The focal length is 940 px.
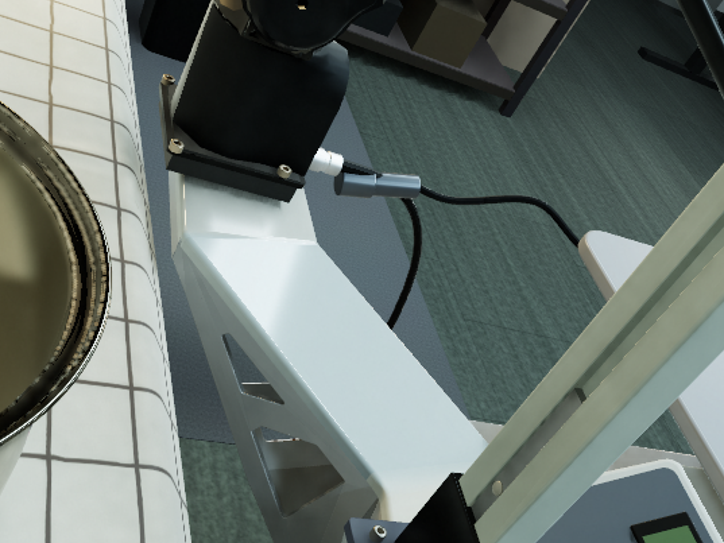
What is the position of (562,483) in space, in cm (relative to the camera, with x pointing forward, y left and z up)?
(35.8, -7.8, -8.2)

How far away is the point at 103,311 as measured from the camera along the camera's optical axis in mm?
303

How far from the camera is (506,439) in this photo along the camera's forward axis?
15.22 inches

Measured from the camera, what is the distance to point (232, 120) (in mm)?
580

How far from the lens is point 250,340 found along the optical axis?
1.894 ft

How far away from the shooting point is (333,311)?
1.994 ft

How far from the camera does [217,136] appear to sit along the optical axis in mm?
586

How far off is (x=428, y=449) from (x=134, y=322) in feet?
0.75

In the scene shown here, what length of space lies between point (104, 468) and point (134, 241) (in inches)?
6.62

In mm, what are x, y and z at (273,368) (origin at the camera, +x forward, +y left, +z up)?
(581, 56, -61)

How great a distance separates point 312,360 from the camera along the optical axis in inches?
23.11

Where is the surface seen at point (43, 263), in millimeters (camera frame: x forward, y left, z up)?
(351, 119, 2)

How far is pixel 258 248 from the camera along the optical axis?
23.12 inches

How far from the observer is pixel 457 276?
222.6 cm
